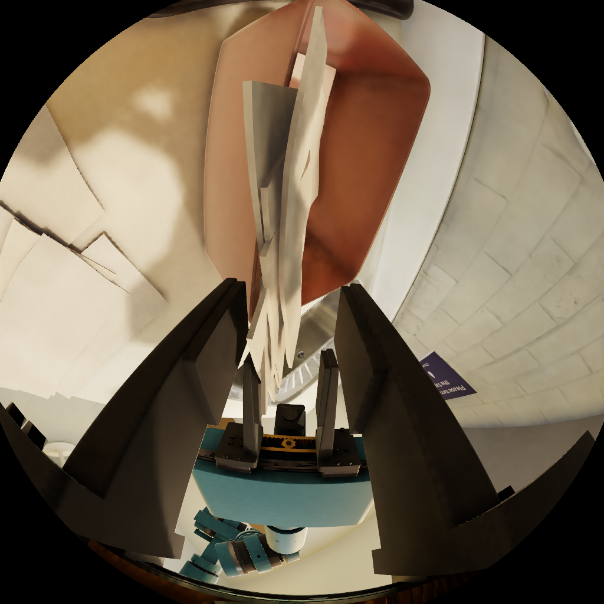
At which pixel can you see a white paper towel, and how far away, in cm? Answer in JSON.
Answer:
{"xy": [289, 291], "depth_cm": 6.5}

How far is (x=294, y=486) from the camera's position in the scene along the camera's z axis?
0.110 metres

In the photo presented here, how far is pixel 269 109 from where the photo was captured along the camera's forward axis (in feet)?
0.093

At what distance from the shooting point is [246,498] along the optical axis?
114mm

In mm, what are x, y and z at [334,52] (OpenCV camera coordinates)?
(23, -179, 86)

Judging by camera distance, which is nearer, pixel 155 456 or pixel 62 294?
pixel 155 456

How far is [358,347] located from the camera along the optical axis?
4.7 cm

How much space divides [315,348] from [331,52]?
0.786 metres

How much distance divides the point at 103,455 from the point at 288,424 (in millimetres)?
164

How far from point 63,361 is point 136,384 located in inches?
9.74

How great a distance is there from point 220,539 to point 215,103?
2.316ft

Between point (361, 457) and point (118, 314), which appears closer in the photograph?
point (361, 457)

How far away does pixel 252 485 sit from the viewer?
111mm

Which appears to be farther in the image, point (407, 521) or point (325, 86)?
point (325, 86)

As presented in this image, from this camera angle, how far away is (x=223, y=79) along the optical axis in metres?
0.083

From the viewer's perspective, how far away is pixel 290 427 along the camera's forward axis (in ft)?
0.518

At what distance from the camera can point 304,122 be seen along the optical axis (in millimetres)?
38

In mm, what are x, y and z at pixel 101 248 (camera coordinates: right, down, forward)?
(-151, -41, 117)
